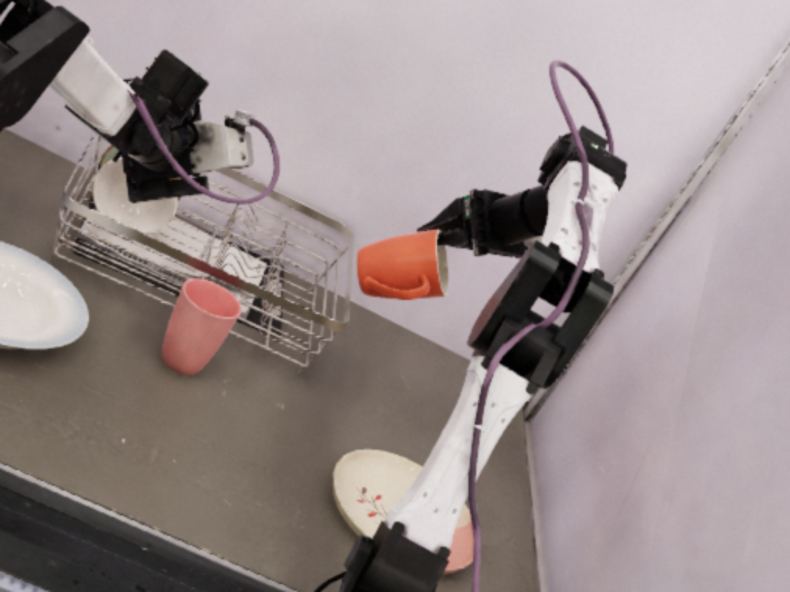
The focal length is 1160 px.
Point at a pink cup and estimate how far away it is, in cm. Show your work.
Pixel: (203, 316)
Endpoints: (175, 371), (218, 285)
Apparent size = √((218 - 175)² + (371 - 285)²) = 96 px
Actual size ≈ 12.2 cm
Depth = focal length · actual size / apparent size = 1160 · 12.2 / 96 = 147.4 cm
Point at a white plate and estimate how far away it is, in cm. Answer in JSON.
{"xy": [39, 299], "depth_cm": 141.3}
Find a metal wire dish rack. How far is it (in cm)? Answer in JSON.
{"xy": [185, 258], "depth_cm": 147.6}
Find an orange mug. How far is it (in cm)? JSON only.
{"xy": [400, 258], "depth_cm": 141.2}
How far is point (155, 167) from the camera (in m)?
1.396
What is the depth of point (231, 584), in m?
1.239
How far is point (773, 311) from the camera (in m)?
1.343
